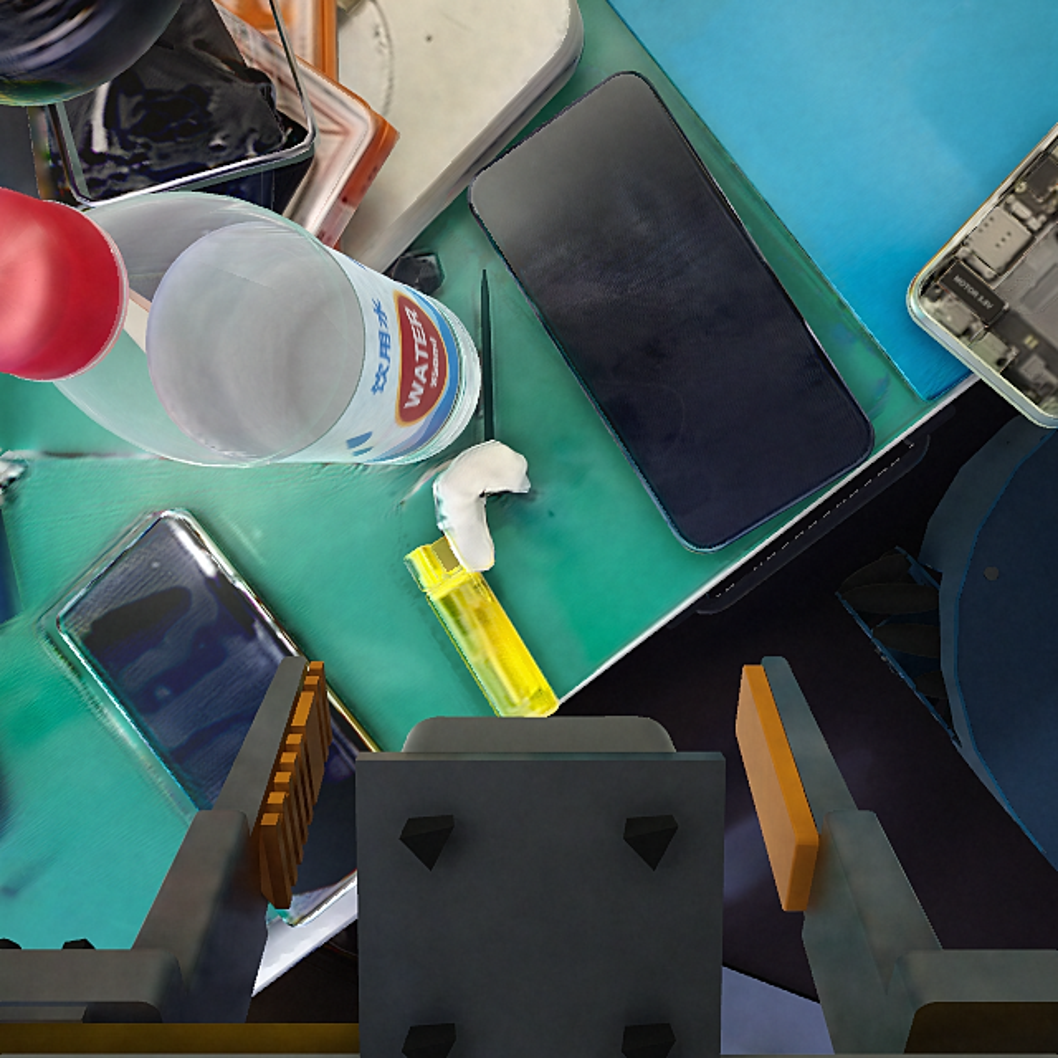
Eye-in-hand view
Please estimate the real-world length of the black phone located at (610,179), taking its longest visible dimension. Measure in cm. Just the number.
16.3
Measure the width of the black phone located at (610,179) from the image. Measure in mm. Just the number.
77
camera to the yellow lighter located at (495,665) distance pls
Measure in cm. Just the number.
38.3
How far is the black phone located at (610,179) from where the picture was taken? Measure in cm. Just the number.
36.4
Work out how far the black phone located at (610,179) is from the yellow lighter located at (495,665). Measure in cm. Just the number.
18.1
